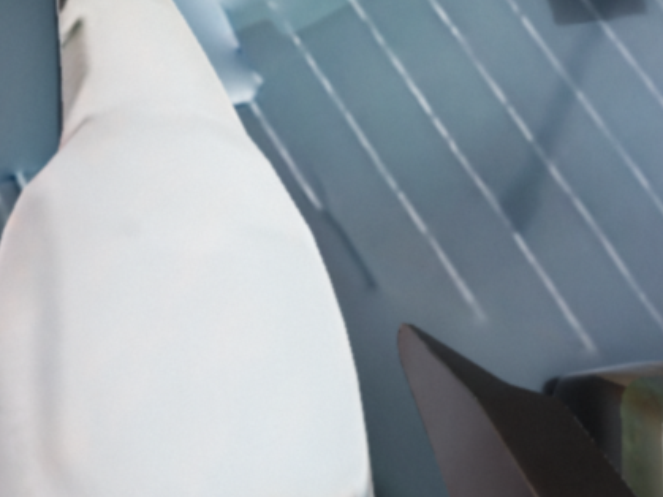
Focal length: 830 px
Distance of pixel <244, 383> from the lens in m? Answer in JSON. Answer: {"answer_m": 0.125}
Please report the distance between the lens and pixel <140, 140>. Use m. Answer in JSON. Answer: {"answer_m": 0.139}
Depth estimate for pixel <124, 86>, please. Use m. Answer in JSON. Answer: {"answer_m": 0.156}
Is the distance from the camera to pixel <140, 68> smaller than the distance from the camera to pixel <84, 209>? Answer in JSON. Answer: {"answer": false}
